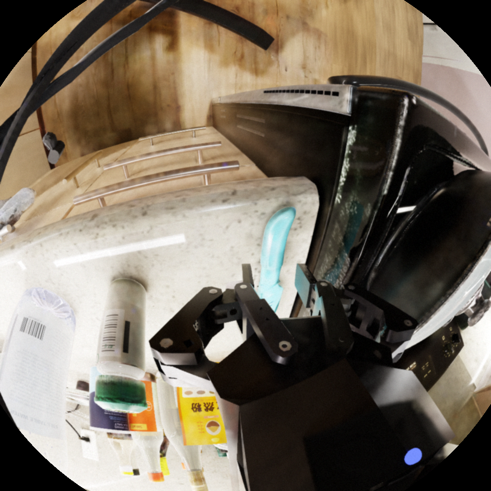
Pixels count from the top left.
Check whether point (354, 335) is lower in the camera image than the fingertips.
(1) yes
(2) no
(1) yes
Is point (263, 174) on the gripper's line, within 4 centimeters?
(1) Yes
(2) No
(2) No
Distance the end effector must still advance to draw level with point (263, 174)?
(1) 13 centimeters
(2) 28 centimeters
(1) 13 centimeters
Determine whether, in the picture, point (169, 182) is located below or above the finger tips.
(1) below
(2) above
(2) above
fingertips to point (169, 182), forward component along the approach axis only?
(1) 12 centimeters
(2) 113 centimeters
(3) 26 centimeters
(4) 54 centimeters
(1) 12 centimeters
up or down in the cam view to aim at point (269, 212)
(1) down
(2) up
(2) up
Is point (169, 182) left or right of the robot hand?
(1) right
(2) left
(2) left
